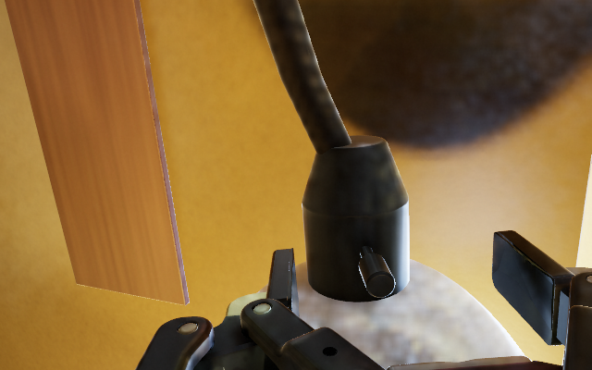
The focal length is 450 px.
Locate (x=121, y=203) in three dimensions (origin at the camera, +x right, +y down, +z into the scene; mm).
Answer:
(-226, 25, 580)

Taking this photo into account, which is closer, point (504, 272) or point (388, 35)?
point (504, 272)

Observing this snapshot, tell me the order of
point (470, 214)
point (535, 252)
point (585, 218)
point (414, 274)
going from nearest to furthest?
point (535, 252), point (414, 274), point (585, 218), point (470, 214)

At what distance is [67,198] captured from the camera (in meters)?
0.618

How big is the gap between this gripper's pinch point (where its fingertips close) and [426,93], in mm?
267

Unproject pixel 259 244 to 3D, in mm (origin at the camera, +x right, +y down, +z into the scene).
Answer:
(-43, 70, 526)

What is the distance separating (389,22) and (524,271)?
0.306 metres

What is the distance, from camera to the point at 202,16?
461 mm

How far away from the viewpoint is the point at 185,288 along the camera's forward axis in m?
0.591

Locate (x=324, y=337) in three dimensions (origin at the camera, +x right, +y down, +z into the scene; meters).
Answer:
(0.006, 0.032, 0.094)

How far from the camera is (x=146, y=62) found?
0.499 meters

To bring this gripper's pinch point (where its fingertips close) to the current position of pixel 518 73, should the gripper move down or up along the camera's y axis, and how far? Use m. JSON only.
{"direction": "up", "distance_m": 0.118}

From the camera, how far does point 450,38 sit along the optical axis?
37.7 centimetres

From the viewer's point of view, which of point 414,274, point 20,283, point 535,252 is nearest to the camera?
point 535,252

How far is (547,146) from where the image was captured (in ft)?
1.229

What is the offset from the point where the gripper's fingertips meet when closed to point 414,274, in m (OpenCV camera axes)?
(0.019, 0.014, 0.034)

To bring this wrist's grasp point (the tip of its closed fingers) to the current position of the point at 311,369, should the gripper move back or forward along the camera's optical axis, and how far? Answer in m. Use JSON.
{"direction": "back", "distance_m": 0.083}

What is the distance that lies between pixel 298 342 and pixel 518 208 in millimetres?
365

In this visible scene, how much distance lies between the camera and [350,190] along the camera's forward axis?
173 millimetres

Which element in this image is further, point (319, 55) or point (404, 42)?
point (319, 55)

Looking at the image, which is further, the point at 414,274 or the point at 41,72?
the point at 41,72

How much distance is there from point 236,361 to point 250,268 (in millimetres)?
438

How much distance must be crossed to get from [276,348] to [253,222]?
1.386ft

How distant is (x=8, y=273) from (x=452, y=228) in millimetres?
721

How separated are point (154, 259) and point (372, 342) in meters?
0.473

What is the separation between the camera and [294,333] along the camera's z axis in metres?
0.103

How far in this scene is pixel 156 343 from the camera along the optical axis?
0.105 m
